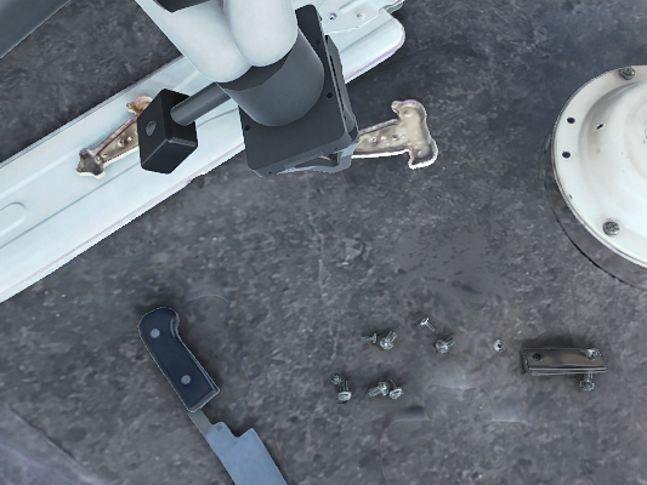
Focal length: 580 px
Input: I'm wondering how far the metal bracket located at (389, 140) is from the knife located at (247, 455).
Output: 26.5 cm
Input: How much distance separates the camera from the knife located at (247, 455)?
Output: 43.7 cm
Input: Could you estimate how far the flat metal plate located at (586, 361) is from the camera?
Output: 45.5 cm
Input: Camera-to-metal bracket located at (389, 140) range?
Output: 46.1 cm
